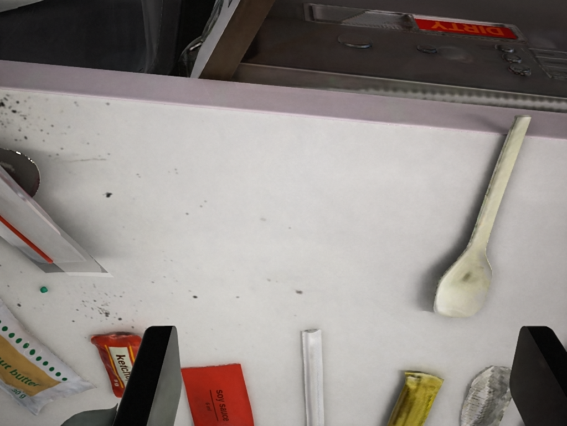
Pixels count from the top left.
In the wrist view, how should the gripper be shifted to sit in line with the yellow packet located at (426, 390)?
Answer:
Right 9.4 cm, then down 22.7 cm
Which way is the peanut butter packet located at (34, 361) from the fingertips, left or right, and how far?
Answer:
Left 19.9 cm
lateral delta fingertips to the cream spoon located at (461, 289)
Answer:
Right 10.6 cm
does the gripper need to shift right to line up with the surface at (224, 321)
Return a boolean.
Answer:
False
